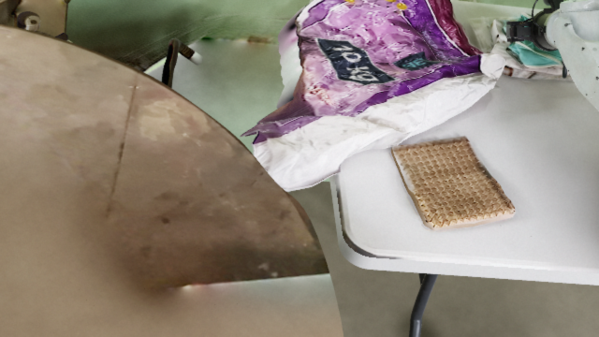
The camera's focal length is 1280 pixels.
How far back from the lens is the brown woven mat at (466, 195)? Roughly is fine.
~2.3 m
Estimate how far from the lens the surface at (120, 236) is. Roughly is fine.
~2.0 m
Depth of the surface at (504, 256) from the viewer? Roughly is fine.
~2.2 m
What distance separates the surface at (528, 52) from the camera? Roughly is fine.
~2.6 m
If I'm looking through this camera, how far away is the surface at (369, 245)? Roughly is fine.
~2.2 m
